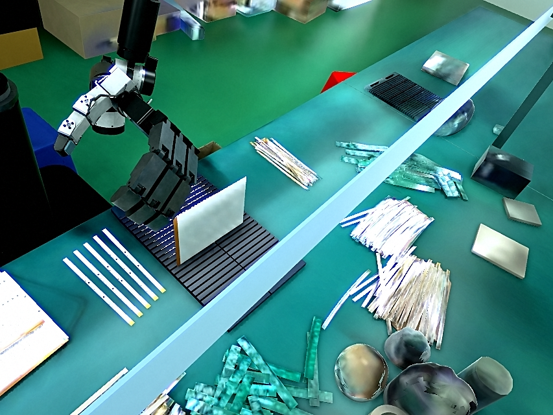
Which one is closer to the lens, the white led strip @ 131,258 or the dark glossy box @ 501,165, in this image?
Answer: white led strip
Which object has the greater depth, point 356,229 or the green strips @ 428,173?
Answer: green strips @ 428,173
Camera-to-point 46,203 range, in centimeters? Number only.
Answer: 122.2
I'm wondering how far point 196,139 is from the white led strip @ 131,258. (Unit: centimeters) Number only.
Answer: 162.5
